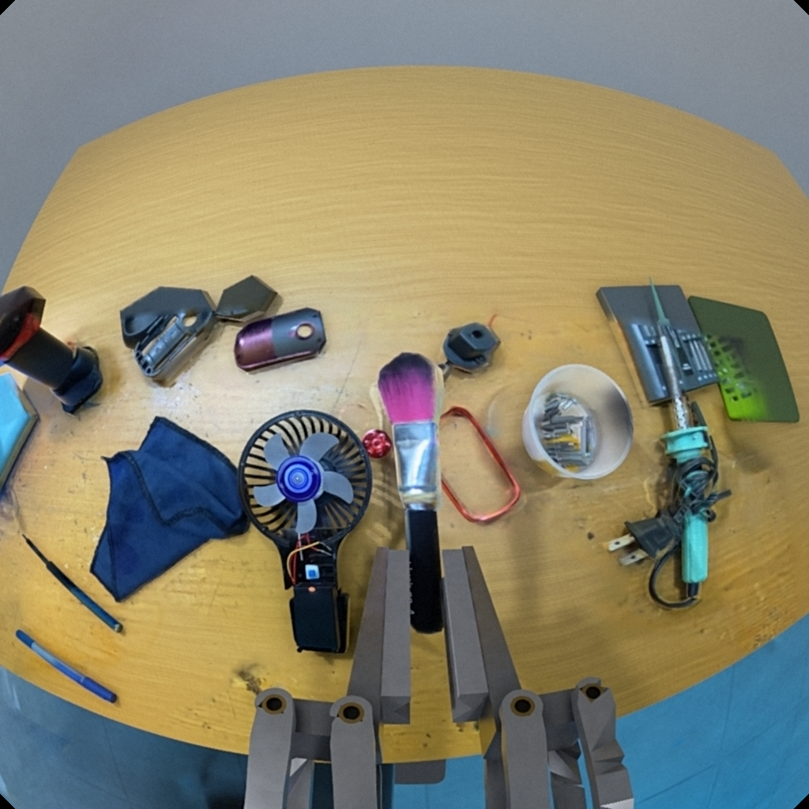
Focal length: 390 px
The distance from the gripper fingertips to the dark blue cloth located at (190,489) is what?

167 millimetres

Are my fingertips within 300 millimetres of the soldering iron located at (662,532)? Yes or no?

yes

The black handheld fan located at (324,621): offset from the fingertips, in the hand frame?

51 millimetres left, then 65 millimetres down, then 26 millimetres forward

